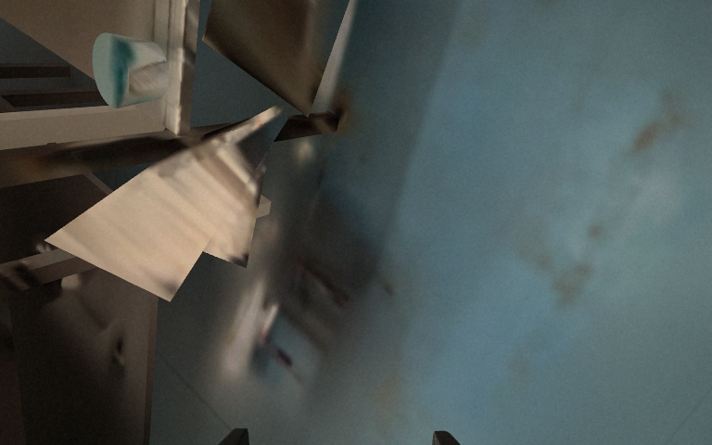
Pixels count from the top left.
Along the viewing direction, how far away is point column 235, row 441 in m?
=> 0.094
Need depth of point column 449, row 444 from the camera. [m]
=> 0.095
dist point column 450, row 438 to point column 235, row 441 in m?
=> 0.041
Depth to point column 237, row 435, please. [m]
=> 0.097
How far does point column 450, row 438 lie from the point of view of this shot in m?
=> 0.097
